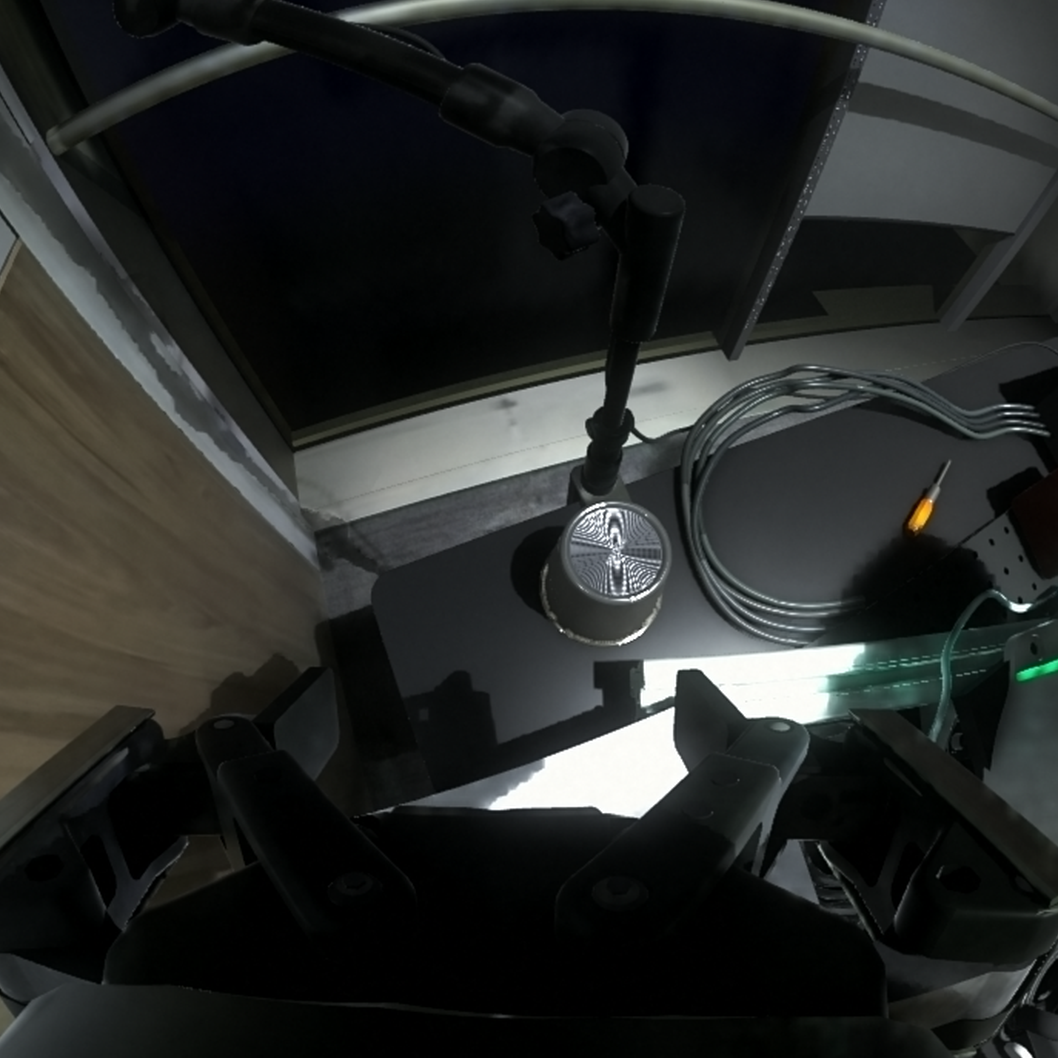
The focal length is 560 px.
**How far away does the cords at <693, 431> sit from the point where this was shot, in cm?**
About 34.9 centimetres

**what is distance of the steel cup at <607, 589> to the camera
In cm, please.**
About 26.1 centimetres

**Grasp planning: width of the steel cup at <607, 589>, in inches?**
About 2.5 inches

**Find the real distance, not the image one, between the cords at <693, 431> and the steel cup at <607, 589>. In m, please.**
About 0.149 metres

